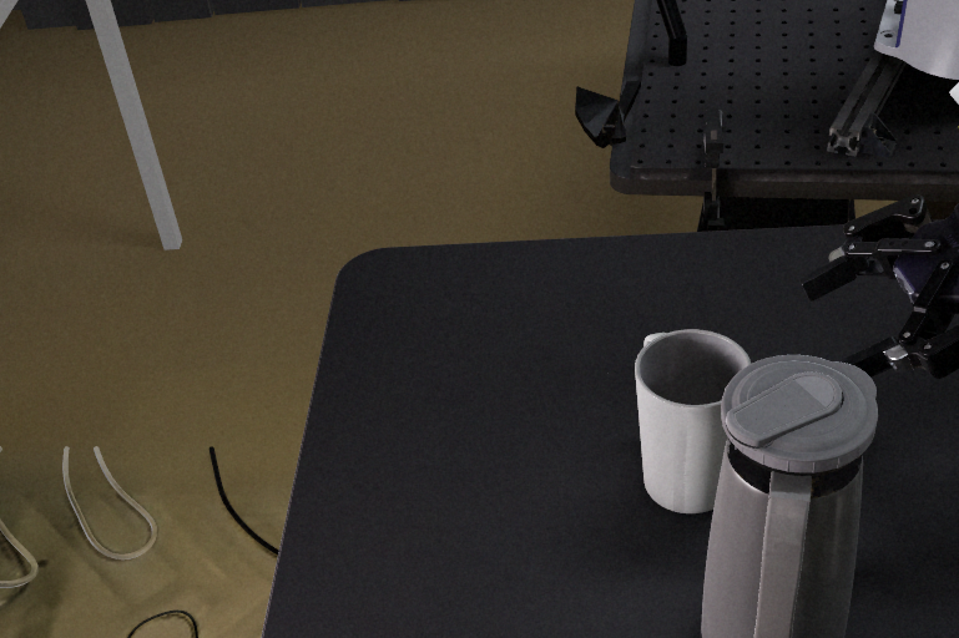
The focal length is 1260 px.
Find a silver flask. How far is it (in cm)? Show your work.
Pixel: (786, 528)
Opposite edges: (705, 561), (852, 580)
Size in the image = sqrt((852 - 705)^2 + (580 - 561)^2) = 148 px
True size: about 9.1 cm
Distance = focal length * true size / size in the image = 1260 * 9.1 / 148 = 77.5 cm
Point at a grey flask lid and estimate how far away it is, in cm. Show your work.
Pixel: (822, 430)
Opposite edges: (721, 414), (877, 414)
Size in the image = 877 - 721 = 156 px
True size: about 8.7 cm
Distance = focal length * true size / size in the image = 1260 * 8.7 / 156 = 70.3 cm
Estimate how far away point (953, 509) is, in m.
0.952
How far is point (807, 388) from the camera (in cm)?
73.3
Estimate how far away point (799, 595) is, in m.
0.779
